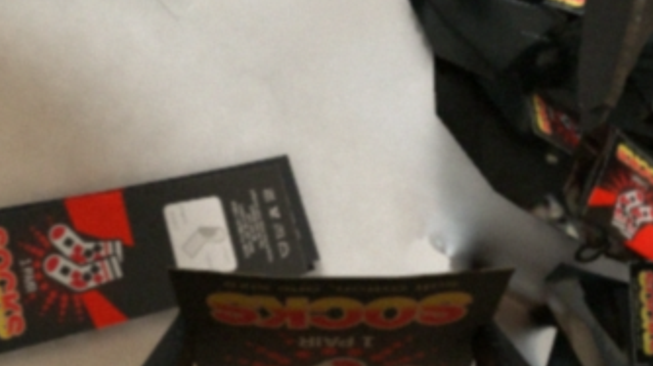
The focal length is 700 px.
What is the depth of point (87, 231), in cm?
34.2
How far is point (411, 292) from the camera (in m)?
0.133
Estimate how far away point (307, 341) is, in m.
0.148
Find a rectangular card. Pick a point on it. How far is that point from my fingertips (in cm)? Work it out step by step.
Where the fingertips would meet: pixel (333, 312), depth ~ 15.7 cm
Rectangular card: pixel (34, 271), depth ~ 32.7 cm
Ahead = object depth - fingertip depth = 32.7 - 15.7 = 17.0 cm
Right of the fingertips ~ -13.5 cm
Down from the fingertips ~ 1.7 cm
Distance = sqrt(ahead**2 + right**2 + down**2) = sqrt(17.0**2 + (-13.5)**2 + 1.7**2) = 21.8 cm
